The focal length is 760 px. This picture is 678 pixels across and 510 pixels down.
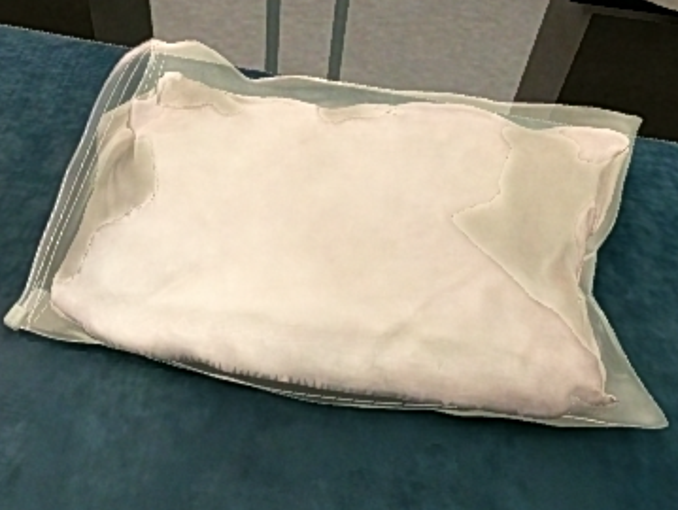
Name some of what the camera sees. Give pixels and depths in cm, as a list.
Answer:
- white plastic bag (542, 214): 35.7 cm

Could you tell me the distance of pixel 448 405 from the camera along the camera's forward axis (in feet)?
1.038

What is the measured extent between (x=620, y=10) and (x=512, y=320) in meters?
0.323

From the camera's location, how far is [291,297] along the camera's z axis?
319mm

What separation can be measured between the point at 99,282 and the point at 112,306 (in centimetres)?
1.3

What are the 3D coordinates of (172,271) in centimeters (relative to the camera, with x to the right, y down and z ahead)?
(-7.2, 0.7, 32.7)

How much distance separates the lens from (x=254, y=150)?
38.5cm

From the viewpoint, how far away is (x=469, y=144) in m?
0.391

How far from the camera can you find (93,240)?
334mm

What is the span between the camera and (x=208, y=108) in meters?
0.392

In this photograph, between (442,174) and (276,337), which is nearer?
(276,337)

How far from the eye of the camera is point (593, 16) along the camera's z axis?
0.549m

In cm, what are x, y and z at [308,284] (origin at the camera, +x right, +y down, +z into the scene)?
(-1.3, 1.3, 32.4)

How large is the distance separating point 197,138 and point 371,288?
120mm

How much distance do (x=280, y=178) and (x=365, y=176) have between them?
41 mm

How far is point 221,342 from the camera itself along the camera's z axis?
314 mm

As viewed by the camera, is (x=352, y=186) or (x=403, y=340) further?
(x=352, y=186)

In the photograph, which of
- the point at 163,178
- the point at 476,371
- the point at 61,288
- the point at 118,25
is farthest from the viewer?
the point at 118,25
